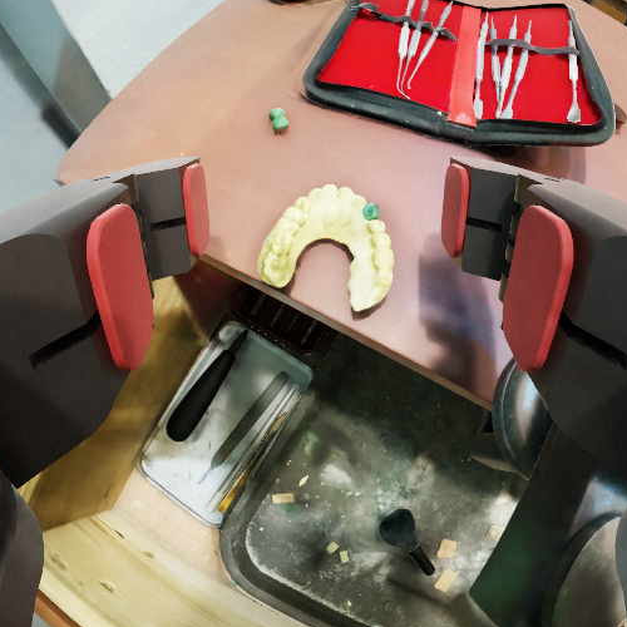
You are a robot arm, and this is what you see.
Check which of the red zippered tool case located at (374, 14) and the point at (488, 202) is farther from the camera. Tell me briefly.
It's the red zippered tool case located at (374, 14).
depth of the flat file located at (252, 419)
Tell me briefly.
Around 36.2 centimetres.
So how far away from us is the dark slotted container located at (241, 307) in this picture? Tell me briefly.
Estimated at 39.5 centimetres.
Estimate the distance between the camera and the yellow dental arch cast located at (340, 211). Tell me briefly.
About 20.2 centimetres.
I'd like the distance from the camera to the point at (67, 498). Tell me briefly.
It's about 25.5 centimetres away.
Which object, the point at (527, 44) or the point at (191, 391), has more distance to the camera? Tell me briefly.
The point at (191, 391) is further away.
